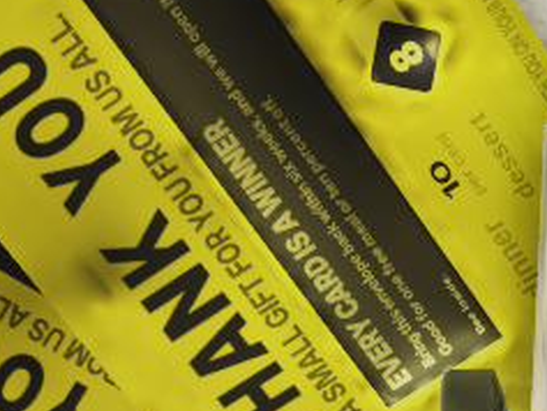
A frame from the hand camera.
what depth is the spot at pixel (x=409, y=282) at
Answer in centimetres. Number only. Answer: 23.1
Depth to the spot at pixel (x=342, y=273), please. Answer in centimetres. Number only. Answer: 23.2
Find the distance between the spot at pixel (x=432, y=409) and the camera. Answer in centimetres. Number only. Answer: 23.7
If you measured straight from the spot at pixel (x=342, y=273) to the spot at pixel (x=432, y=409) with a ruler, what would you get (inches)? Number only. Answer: 1.3
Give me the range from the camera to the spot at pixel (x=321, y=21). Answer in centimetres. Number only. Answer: 21.9
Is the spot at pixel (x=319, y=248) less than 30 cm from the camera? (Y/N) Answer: Y.
